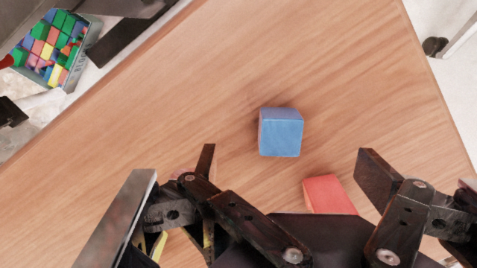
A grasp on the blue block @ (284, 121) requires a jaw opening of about 34 mm.
